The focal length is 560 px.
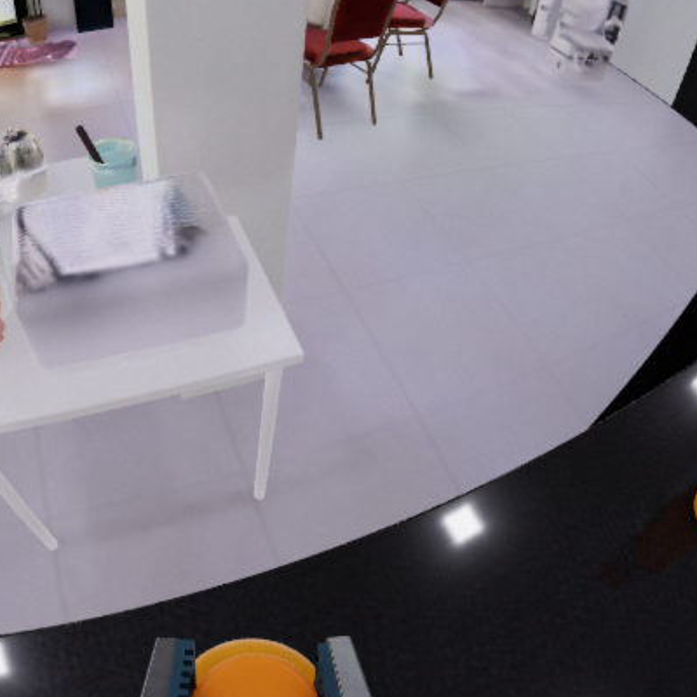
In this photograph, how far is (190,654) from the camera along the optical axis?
113mm

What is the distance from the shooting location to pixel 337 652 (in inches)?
4.61

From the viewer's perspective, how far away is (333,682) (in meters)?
0.11

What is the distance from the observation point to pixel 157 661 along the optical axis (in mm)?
107

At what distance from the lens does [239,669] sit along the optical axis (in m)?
0.11
